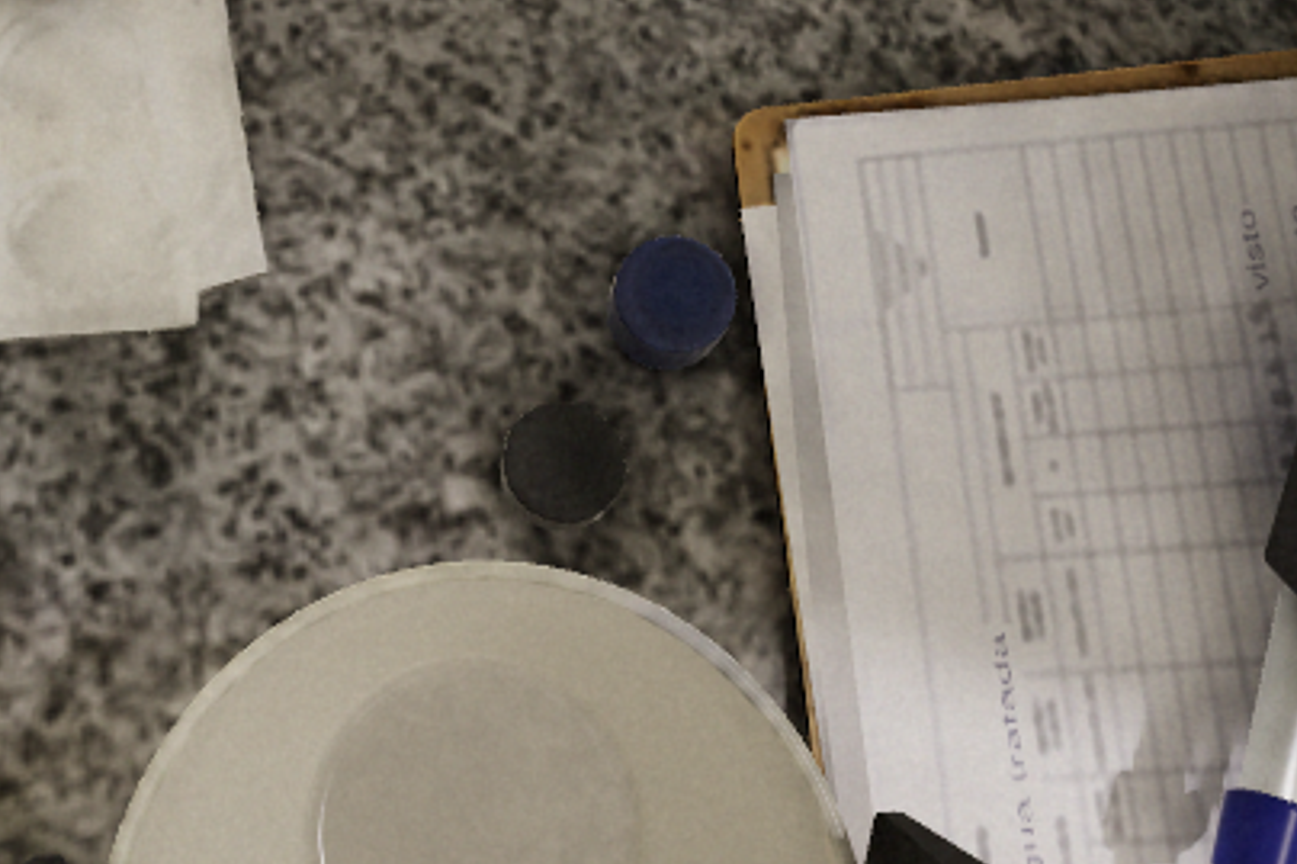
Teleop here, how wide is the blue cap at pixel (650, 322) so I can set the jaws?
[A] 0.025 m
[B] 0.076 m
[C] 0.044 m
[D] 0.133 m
A
